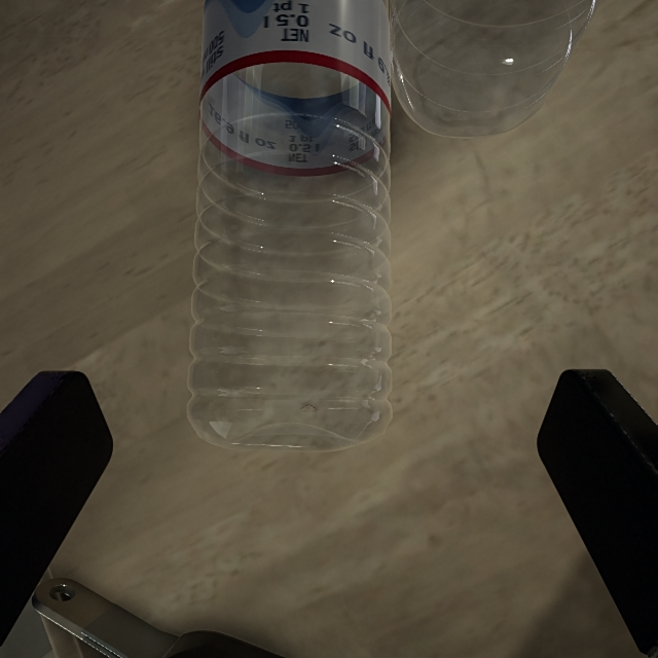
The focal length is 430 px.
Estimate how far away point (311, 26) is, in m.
0.118
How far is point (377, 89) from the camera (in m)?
0.129
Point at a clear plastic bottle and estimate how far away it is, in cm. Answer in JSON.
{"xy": [305, 378], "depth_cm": 10.6}
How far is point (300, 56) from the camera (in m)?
0.116
